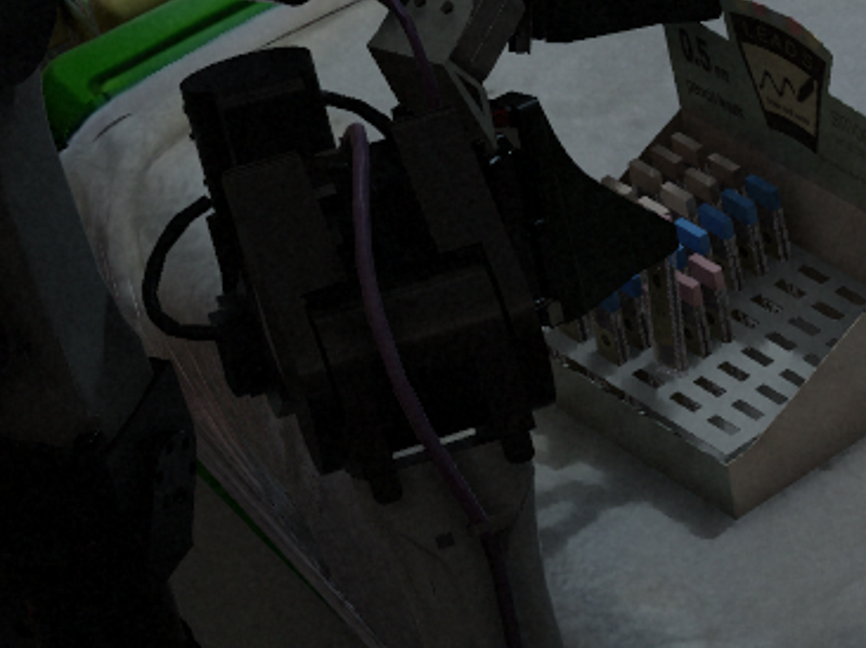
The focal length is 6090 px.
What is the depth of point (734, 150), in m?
2.778
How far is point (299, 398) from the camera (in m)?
2.232
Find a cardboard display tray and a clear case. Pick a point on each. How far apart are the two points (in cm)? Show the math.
Cardboard display tray: pixel (734, 93), depth ≈ 275.2 cm
Clear case: pixel (673, 341), depth ≈ 267.7 cm
Gap across the image ≈ 11.4 cm
Depth gap = 275.2 − 267.7 = 7.5 cm
Total distance = √(gap across the image² + depth gap²) = √(11.4² + 7.5²) = 13.6 cm
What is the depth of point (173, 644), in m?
2.618
